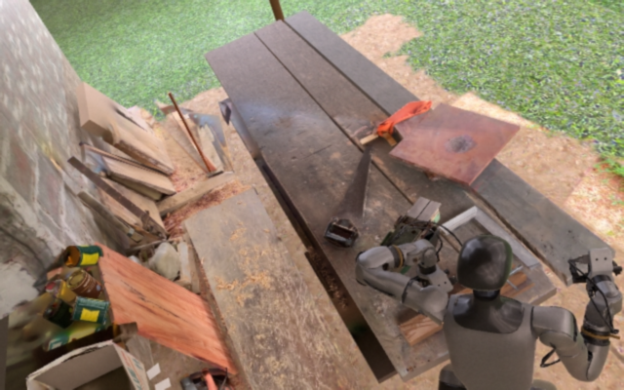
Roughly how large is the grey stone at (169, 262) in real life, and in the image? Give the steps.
True size ≈ 16.3 cm
Edges: (156, 251), (178, 270)
Apparent size = sqrt((178 - 156)^2 + (270 - 251)^2) = 29 px
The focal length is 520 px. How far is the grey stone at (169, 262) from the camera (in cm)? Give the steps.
Depth = focal length * true size / apparent size = 520 * 16.3 / 29 = 292.3 cm
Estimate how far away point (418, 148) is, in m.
2.03
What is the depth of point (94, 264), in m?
2.29
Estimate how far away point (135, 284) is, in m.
2.36
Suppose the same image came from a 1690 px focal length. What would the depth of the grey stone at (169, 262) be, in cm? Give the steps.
Depth = focal length * true size / apparent size = 1690 * 16.3 / 29 = 949.9 cm
